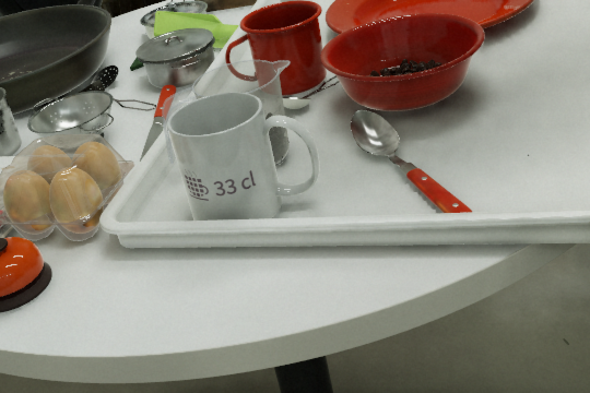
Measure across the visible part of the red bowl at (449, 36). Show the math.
True size ≈ 13.8 cm
Edge pixels: (336, 76), (480, 47)
Size in the image = √((480 − 336)² + (76 − 47)²) = 147 px
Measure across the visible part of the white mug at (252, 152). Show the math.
True size ≈ 11.3 cm
Edge pixels: (180, 173), (311, 136)
Size in the image = √((311 − 180)² + (173 − 136)²) = 136 px
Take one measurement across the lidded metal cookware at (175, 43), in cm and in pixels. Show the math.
True size ≈ 10.0 cm
Edge pixels: (135, 54), (212, 34)
Size in the image = √((212 − 135)² + (54 − 34)²) = 80 px
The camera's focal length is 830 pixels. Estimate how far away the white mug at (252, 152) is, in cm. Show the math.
Distance from the camera = focal length × true size ÷ size in the image = 830 × 11.3 ÷ 136 = 69.0 cm
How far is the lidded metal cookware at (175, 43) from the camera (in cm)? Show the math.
Distance from the camera = focal length × true size ÷ size in the image = 830 × 10.0 ÷ 80 = 103.8 cm
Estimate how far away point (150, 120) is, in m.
0.960
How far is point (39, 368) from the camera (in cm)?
63.5
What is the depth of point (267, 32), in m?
0.879
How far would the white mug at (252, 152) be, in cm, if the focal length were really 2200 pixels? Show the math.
Distance from the camera = focal length × true size ÷ size in the image = 2200 × 11.3 ÷ 136 = 182.8 cm
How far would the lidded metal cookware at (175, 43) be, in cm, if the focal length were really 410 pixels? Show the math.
Distance from the camera = focal length × true size ÷ size in the image = 410 × 10.0 ÷ 80 = 51.2 cm
